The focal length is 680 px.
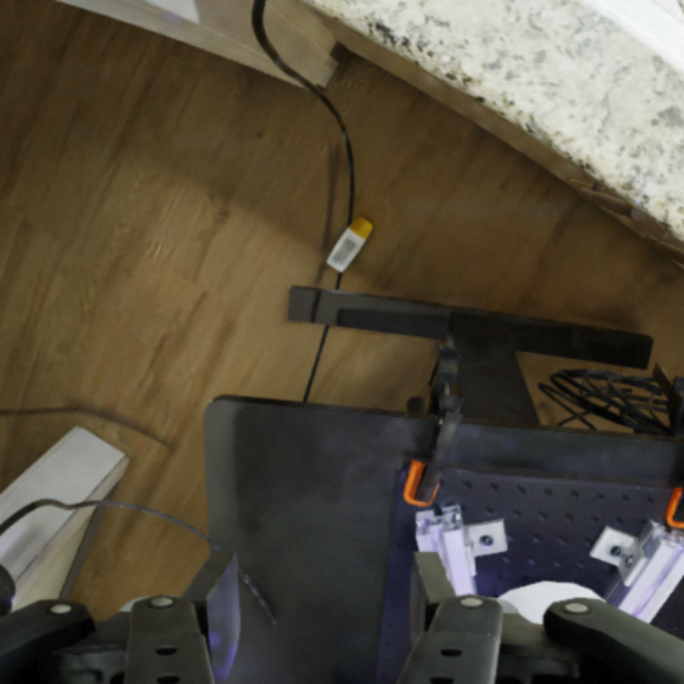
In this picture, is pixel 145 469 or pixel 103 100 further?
pixel 145 469

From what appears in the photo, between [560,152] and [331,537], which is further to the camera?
[331,537]

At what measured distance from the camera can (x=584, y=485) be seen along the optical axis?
23.06 inches

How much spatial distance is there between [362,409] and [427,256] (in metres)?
0.706

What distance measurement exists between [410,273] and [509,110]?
87.5 centimetres

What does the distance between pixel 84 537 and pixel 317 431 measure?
1.072 m

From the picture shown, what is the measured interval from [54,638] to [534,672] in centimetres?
8.3

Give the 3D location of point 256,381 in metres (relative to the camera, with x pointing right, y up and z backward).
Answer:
(-0.175, -0.080, -1.387)

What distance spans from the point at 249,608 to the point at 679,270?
3.315ft

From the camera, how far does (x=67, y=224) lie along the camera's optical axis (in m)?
1.339

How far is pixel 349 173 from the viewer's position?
4.082 ft

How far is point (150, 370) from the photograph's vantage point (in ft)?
4.628

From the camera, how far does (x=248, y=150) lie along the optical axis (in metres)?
1.254

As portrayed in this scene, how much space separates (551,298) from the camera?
1262mm

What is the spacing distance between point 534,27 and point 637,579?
475 mm

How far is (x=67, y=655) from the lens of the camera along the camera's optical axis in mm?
104

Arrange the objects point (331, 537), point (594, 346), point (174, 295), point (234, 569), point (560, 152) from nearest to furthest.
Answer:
point (234, 569) → point (560, 152) → point (331, 537) → point (594, 346) → point (174, 295)

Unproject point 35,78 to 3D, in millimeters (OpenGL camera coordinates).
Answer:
(-632, 556, -1256)

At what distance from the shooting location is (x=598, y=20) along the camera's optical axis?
1.257 ft

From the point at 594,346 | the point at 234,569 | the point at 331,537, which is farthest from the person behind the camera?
the point at 594,346

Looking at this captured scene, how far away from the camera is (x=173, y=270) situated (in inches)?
52.78

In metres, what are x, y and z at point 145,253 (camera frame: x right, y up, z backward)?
(-0.396, 0.181, -1.338)

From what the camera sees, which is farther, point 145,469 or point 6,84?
point 145,469
